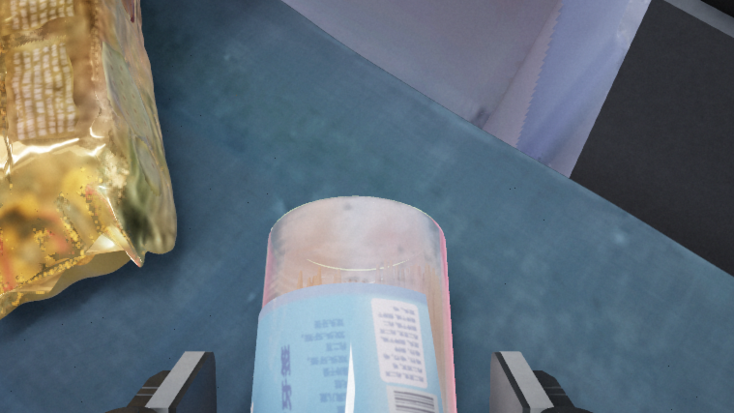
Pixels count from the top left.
### Need depth of the surface at (x=181, y=405) from the camera.
6.1in.

### Quick one: the surface at (x=689, y=1) or the surface at (x=565, y=18), which is farther out from the camera?
The surface at (x=565, y=18).

### Looking at this photo, what's the depth of the surface at (x=557, y=391)?
6.6in.

### Which is at less depth: the surface at (x=660, y=174) or the surface at (x=146, y=179)?
The surface at (x=146, y=179).

### Say the depth of the surface at (x=437, y=401).
6.7in.

